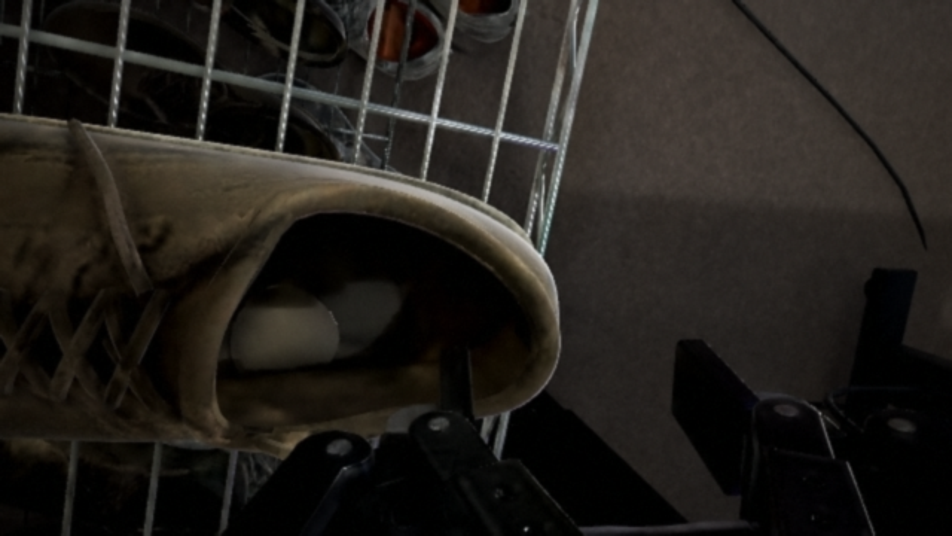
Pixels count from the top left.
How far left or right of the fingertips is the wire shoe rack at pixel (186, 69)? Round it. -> Left by 13 centimeters.
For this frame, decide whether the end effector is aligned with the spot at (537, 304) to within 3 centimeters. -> Yes.
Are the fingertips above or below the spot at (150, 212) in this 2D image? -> Below.
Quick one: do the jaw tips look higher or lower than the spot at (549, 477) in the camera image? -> Higher.
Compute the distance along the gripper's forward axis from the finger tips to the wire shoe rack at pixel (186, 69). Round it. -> 10 centimeters.
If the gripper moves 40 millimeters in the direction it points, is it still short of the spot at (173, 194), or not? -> No.
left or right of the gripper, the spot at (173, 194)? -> Left.
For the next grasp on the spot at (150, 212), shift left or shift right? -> Left.
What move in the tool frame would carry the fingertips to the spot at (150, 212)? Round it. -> Left by 11 centimeters, then up by 4 centimeters, then forward by 2 centimeters.
